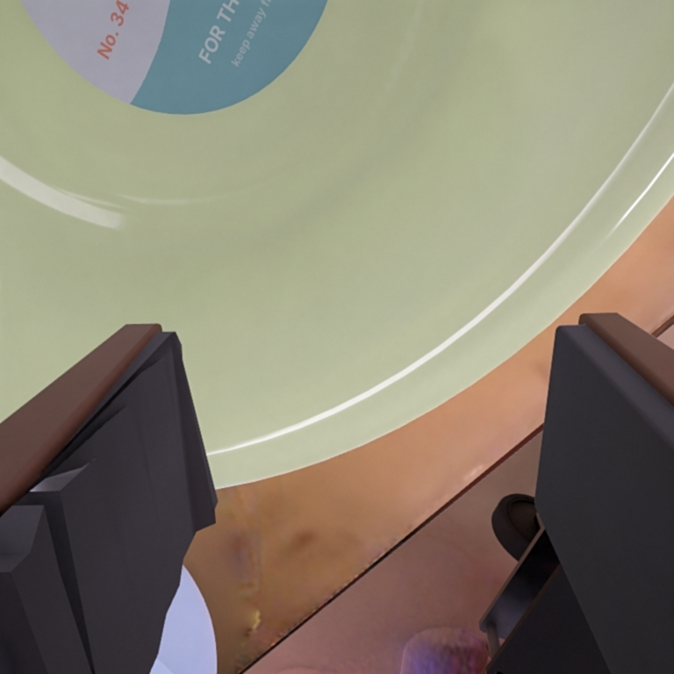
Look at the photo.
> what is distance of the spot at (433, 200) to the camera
17.1 cm
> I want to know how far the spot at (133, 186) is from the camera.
25.4 cm
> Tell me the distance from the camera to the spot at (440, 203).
16.5 cm
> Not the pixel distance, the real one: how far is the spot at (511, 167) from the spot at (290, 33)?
13.2 cm
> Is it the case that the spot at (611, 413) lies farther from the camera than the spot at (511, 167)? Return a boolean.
false
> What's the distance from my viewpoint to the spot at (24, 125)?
24.8 cm
